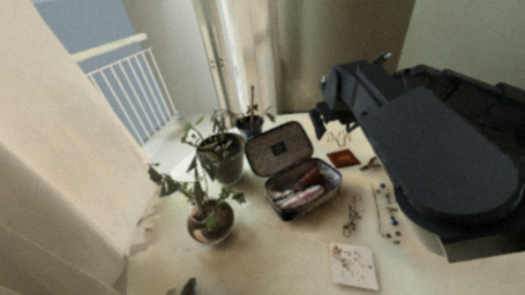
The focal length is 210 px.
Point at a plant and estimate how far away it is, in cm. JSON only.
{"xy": [229, 165], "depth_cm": 57.6}
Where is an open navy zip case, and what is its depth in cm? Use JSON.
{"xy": [265, 152], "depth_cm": 59.9}
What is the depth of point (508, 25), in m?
1.57
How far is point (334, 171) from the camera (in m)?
0.57
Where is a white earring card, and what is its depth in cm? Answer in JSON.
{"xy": [358, 258], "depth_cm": 43.2}
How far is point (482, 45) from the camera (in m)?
1.68
